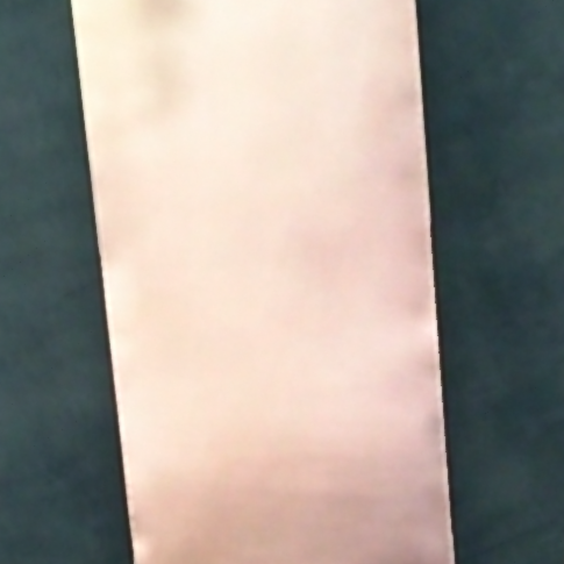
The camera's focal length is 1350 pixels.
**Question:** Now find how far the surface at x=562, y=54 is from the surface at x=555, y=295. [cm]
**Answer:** 3.7 centimetres

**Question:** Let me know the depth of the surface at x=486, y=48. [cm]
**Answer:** I'd estimate 20.6 centimetres.

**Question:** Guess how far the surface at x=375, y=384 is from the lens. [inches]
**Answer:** About 6.7 inches from the camera.

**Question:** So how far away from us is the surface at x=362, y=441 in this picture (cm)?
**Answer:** I'd say 17.0 centimetres.

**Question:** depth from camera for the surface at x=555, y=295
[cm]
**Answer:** It's roughly 21.0 centimetres from the lens.

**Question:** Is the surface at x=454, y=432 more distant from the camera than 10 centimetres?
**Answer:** Yes

